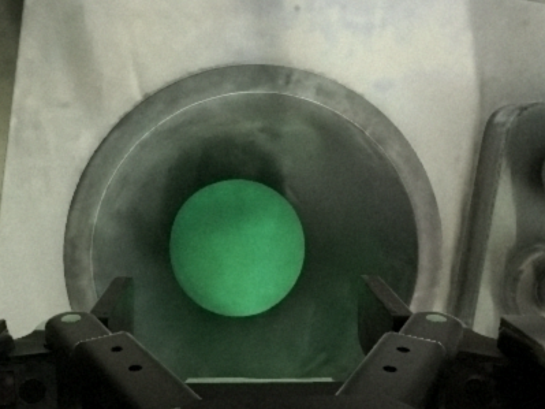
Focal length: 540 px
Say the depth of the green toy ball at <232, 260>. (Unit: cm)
Around 23.4 centimeters
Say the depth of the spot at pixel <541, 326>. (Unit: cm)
Around 12.8 centimeters
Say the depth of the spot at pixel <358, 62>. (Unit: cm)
Around 23.3 centimeters
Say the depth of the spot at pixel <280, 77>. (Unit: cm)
Around 22.6 centimeters
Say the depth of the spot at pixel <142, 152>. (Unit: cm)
Around 23.8 centimeters
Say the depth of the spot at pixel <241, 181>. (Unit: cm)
Around 25.7 centimeters
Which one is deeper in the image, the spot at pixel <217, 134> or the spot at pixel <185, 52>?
The spot at pixel <217, 134>
